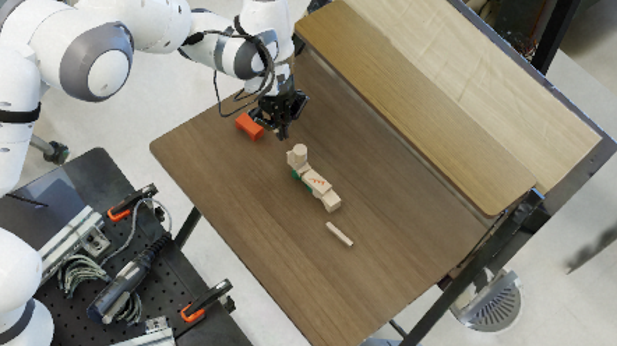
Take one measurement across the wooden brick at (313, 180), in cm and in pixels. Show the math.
Physical size: about 6.3 cm
Endpoints: (305, 173), (327, 192)
Apparent size = sqrt((327 - 305)^2 + (192 - 173)^2) = 29 px
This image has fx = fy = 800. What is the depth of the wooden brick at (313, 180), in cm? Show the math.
Depth = focal length * physical size / apparent size = 800 * 6.3 / 29 = 173.8 cm
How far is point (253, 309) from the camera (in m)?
2.29
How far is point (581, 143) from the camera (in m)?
1.58
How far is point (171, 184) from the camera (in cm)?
249.4
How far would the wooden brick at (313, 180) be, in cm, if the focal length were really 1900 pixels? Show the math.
Depth = focal length * physical size / apparent size = 1900 * 6.3 / 29 = 412.8 cm
